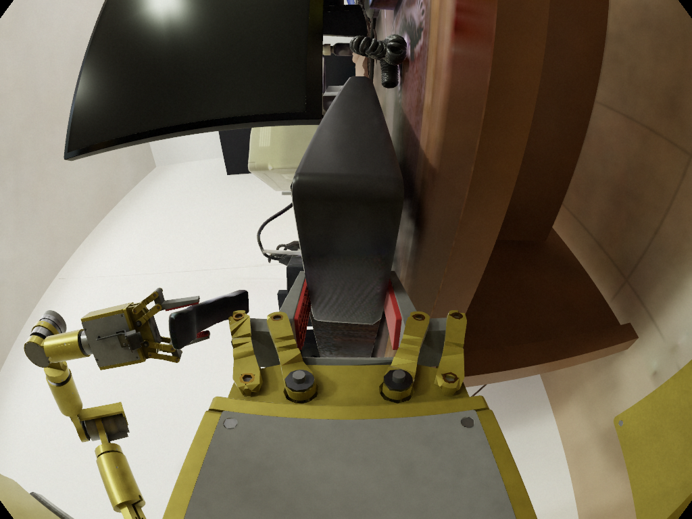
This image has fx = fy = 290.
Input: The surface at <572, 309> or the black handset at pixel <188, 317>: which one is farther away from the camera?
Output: surface at <572, 309>
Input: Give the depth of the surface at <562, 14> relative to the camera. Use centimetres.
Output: 36.9
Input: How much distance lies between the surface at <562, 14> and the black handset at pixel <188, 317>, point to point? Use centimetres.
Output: 98.3
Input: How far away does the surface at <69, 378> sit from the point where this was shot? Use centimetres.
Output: 36.9
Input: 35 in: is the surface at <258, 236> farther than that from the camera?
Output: No.
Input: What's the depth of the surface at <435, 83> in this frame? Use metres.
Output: 0.142
